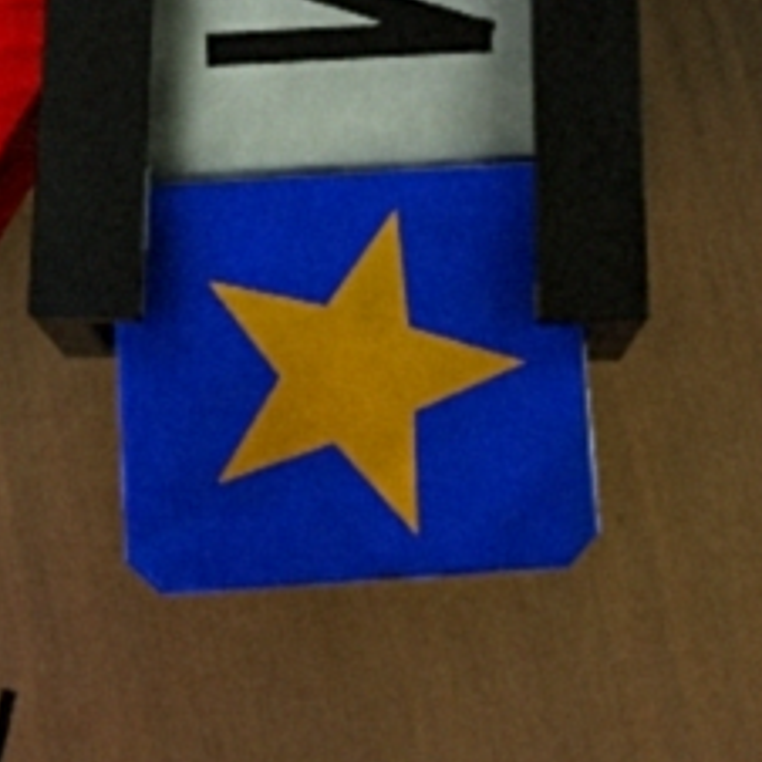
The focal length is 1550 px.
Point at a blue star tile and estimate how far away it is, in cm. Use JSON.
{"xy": [247, 379], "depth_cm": 11.1}
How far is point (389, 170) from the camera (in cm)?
11.6
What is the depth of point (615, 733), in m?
0.227
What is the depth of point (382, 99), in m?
0.116
